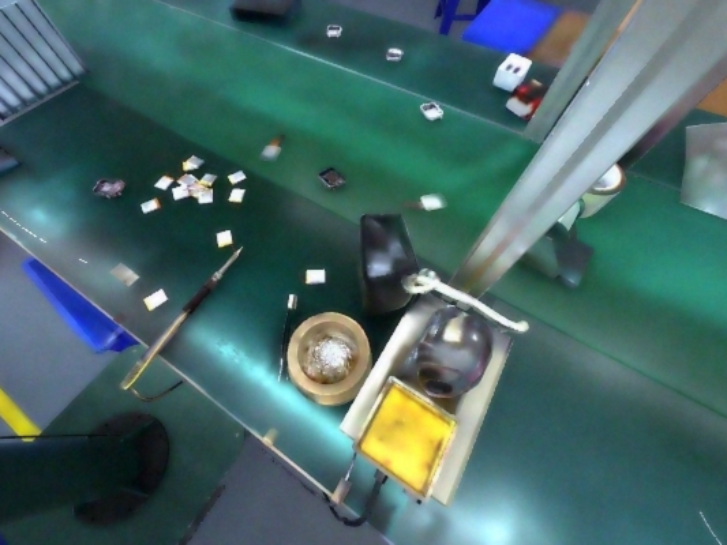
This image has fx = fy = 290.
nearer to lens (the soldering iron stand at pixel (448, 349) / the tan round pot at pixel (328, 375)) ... soldering iron stand
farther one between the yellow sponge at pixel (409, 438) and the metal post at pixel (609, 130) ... yellow sponge
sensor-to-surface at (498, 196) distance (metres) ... 0.519
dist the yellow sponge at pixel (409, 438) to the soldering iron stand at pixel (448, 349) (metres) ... 0.089
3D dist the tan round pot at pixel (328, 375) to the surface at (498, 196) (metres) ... 0.415
